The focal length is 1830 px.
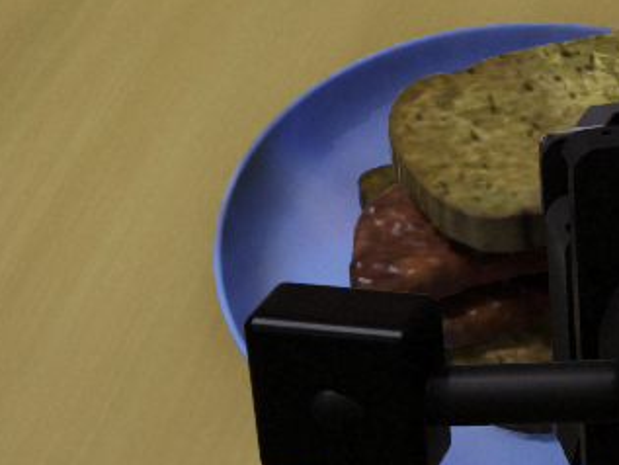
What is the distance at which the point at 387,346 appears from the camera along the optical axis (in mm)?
401

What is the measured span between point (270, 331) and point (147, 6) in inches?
12.93

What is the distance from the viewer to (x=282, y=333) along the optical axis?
1.347 feet

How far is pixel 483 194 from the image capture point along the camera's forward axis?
1.730 ft

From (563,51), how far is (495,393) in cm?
20.8

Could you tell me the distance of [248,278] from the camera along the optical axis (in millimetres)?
584

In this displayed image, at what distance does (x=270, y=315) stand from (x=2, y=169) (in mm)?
264

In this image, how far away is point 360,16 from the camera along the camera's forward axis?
70.6 centimetres

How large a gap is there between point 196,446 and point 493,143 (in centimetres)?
12.9

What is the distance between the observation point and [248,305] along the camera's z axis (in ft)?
1.887

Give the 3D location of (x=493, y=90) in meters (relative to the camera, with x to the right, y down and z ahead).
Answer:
(0.058, -0.045, 0.574)

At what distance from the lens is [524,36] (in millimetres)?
642

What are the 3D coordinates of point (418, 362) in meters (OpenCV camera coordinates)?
(0.024, 0.029, 0.403)

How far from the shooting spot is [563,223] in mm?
428

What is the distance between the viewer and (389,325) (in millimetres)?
403

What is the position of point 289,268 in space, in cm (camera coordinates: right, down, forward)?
(-0.6, 1.2, 59.9)

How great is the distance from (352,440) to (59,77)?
31.1 cm
